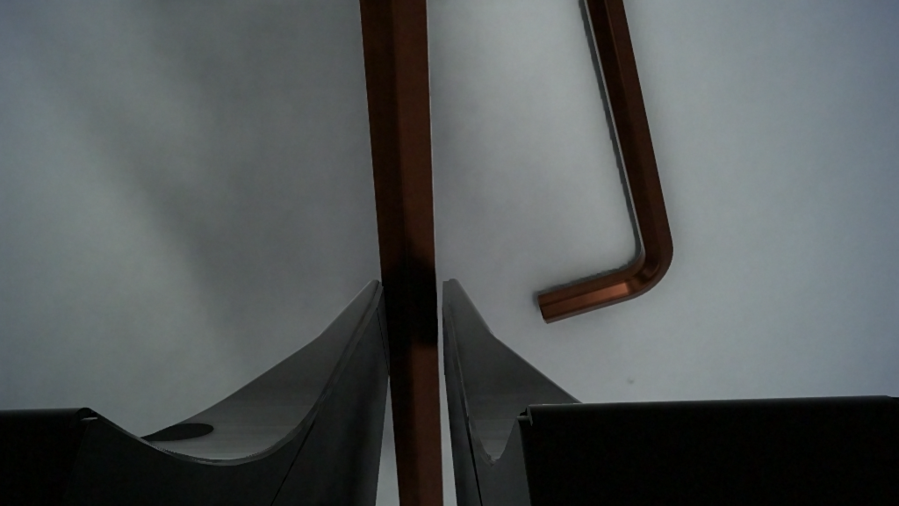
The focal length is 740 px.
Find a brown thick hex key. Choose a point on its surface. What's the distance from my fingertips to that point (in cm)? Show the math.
Where the fingertips would meet: pixel (409, 271), depth ≈ 14.2 cm
Brown thick hex key: pixel (386, 98), depth ≈ 11.8 cm
Ahead = object depth - fingertip depth = 11.8 - 14.2 = -2.4 cm
Right of the fingertips ≈ -0.2 cm
Down from the fingertips ≈ -2.8 cm
Distance = √(ahead² + right² + down²) = √((-2.4)² + (-0.2)² + (-2.8)²) = 3.7 cm
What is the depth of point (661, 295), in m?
0.22
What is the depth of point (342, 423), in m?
0.10
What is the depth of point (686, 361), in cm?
23.5
